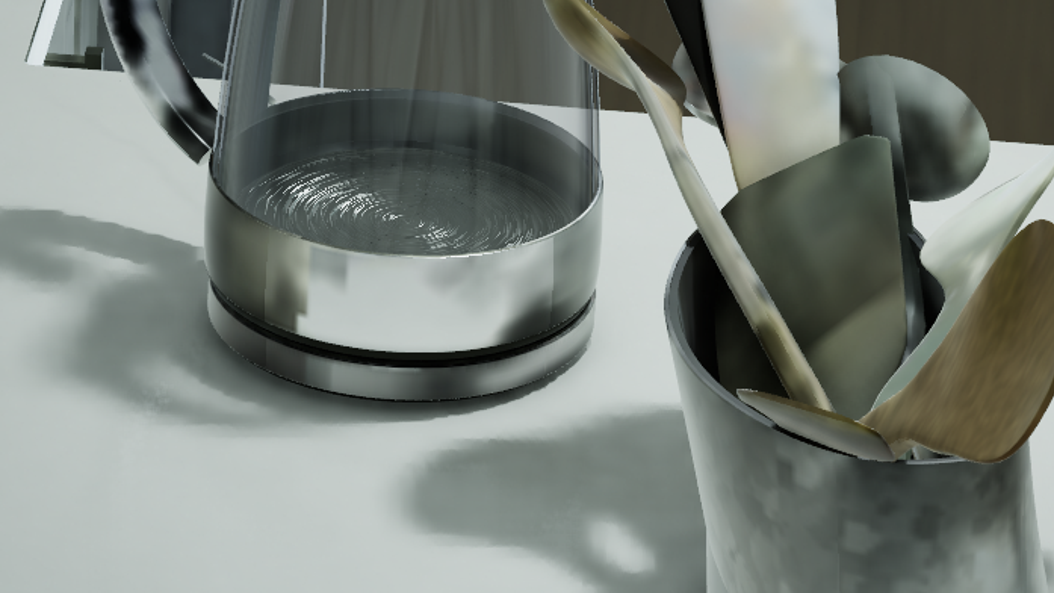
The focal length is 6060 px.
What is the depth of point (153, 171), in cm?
252.2
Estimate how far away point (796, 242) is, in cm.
219.5
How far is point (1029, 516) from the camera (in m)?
2.097
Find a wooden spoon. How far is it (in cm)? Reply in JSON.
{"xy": [968, 413], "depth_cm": 199.2}
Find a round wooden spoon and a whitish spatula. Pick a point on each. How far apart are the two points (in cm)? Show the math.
Round wooden spoon: at (750, 294), depth: about 217.4 cm
Whitish spatula: at (791, 15), depth: about 224.3 cm
Gap across the image: about 10.2 cm
Depth gap = 224.3 - 217.4 = 6.9 cm
Straight-line distance = sqrt(gap across the image^2 + depth gap^2) = sqrt(10.2^2 + 6.9^2) = 12.3 cm
